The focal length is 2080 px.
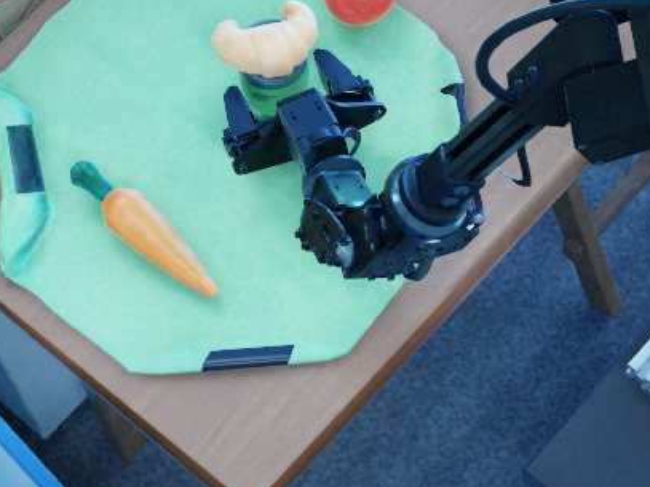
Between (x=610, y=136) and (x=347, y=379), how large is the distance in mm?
366

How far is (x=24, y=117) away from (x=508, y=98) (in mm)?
431

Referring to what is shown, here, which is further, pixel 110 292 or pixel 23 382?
pixel 23 382

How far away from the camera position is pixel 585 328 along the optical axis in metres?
2.013

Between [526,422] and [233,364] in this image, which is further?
[526,422]

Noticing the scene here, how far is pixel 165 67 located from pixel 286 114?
0.486ft

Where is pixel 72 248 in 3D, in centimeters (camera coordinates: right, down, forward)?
(-15.8, 0.3, 130.3)

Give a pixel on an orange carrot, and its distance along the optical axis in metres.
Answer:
[123,209], 1.278 metres

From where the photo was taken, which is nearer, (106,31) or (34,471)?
(34,471)

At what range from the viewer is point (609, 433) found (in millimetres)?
1282

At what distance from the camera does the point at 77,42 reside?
1.358 metres

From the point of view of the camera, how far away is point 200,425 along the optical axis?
4.128 feet

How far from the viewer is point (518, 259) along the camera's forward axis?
204.3 centimetres

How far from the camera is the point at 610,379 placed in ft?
4.249

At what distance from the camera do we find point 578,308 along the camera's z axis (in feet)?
6.631

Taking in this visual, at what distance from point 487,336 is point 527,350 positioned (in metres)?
0.041

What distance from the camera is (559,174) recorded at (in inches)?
51.66

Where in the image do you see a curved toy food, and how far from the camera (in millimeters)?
[275,53], 1254 millimeters

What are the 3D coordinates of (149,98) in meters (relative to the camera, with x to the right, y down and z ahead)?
(-0.113, -0.093, 1.340)
